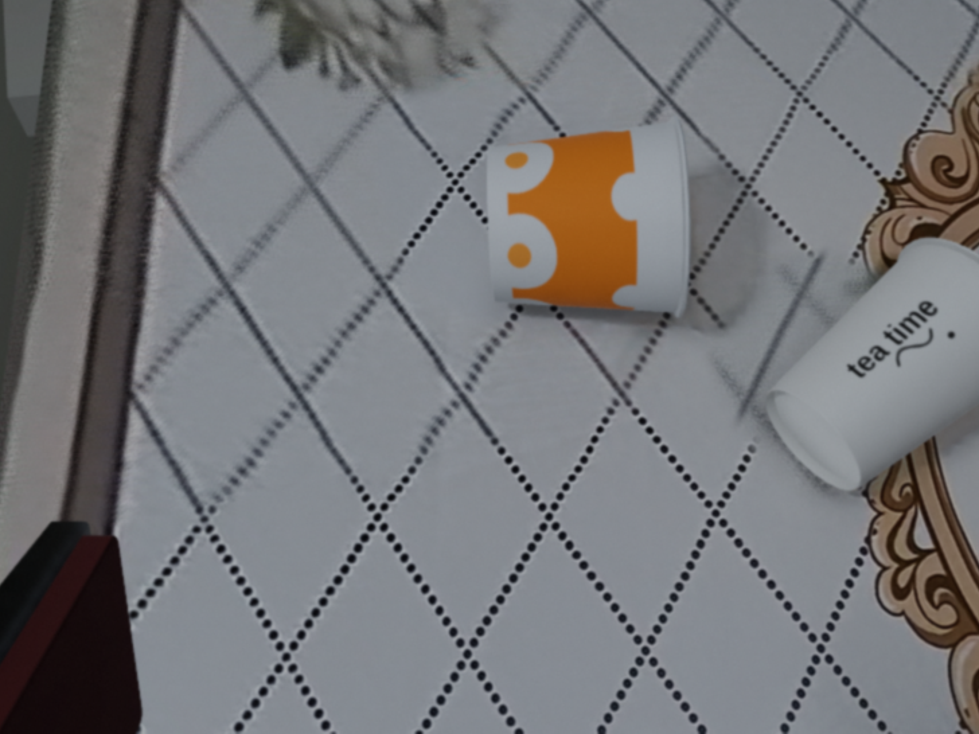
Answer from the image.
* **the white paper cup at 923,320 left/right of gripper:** right
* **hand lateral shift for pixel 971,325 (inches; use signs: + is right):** 6.9
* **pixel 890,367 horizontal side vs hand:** right
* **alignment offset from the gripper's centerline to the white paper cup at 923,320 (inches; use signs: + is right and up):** [6.2, -3.3]
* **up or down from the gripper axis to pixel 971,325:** down
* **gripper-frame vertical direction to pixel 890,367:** down
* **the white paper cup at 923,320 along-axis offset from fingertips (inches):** 12.2
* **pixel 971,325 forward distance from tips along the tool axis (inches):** 12.1
